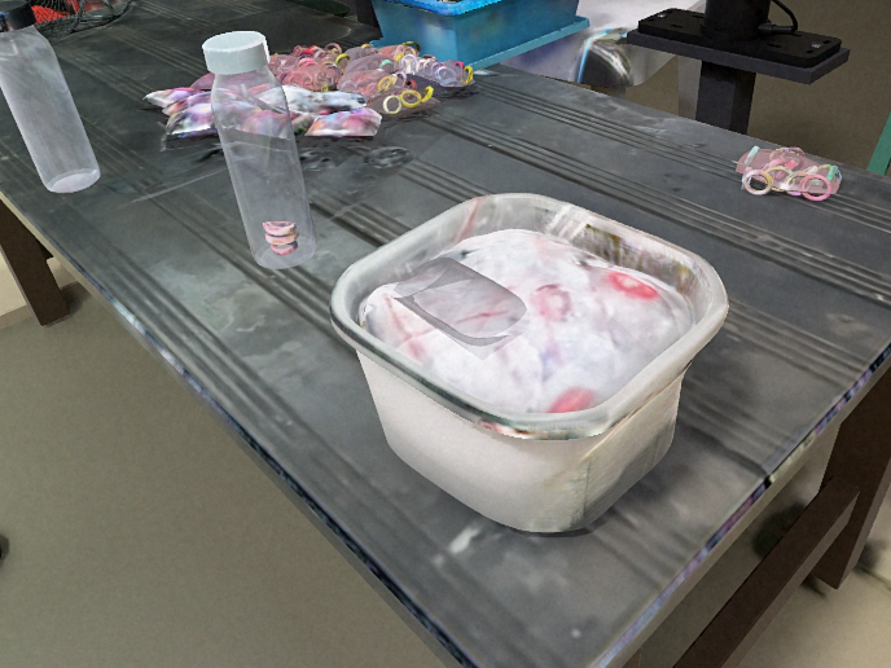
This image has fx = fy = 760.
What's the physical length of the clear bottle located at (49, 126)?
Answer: around 5.1 inches
